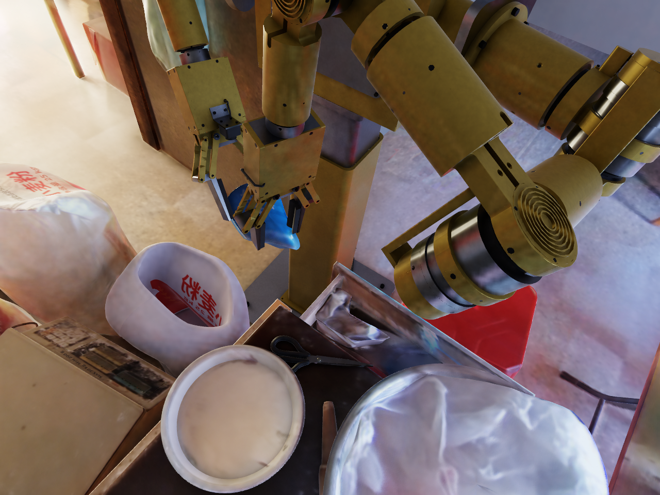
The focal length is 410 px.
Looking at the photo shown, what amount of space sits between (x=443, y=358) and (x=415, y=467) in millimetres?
335

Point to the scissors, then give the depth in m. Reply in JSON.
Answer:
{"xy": [315, 359], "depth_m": 0.714}

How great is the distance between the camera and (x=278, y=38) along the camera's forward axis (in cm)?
33.9

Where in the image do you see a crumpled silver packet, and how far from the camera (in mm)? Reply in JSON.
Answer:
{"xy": [356, 332], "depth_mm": 834}

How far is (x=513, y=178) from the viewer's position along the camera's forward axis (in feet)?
1.042

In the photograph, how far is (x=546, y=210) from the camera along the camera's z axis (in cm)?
31.7

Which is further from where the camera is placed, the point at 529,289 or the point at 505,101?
the point at 529,289

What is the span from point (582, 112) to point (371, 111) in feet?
1.060

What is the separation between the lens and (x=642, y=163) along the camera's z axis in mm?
510

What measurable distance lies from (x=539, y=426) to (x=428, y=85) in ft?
1.674

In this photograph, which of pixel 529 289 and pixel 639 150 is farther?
pixel 529 289

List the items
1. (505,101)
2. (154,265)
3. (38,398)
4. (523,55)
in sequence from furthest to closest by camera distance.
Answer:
(154,265) > (38,398) > (505,101) > (523,55)

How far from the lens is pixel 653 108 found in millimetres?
444

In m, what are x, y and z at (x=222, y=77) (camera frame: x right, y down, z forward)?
(-0.158, -0.251, 0.601)

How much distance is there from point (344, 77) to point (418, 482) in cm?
62.7

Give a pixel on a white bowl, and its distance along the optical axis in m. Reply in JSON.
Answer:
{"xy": [235, 438], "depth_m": 0.590}

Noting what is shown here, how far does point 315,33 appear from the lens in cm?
35.1

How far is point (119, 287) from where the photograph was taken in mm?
876

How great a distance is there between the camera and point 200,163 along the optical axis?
60.8 centimetres

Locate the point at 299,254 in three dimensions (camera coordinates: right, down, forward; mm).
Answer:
(-89, 20, 1199)
